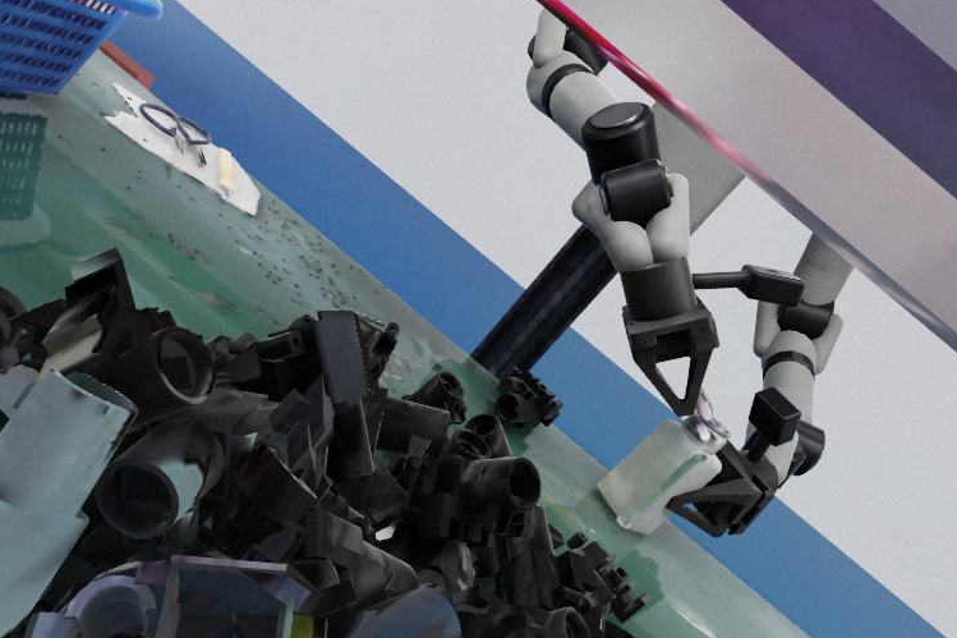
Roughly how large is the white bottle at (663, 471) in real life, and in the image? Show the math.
True size ≈ 10.5 cm
Edges: (614, 518), (694, 443)
Size in the image = √((694 - 614)² + (518 - 443)²) = 110 px
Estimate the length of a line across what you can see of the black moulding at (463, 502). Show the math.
True size ≈ 6.8 cm
Edges: (406, 504), (539, 501)
Size in the image = √((539 - 406)² + (504 - 501)²) = 133 px
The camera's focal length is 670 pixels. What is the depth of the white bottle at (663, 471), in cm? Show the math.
Depth = focal length × true size / size in the image = 670 × 10.5 / 110 = 64.0 cm
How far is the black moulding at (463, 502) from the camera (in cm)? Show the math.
Depth = focal length × true size / size in the image = 670 × 6.8 / 133 = 34.3 cm
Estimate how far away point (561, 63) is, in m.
0.735
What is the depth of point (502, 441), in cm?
47.8
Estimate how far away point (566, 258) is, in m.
1.148
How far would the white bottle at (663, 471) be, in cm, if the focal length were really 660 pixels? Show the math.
Depth = focal length × true size / size in the image = 660 × 10.5 / 110 = 63.0 cm
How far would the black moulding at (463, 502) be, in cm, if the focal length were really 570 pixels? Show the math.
Depth = focal length × true size / size in the image = 570 × 6.8 / 133 = 29.1 cm
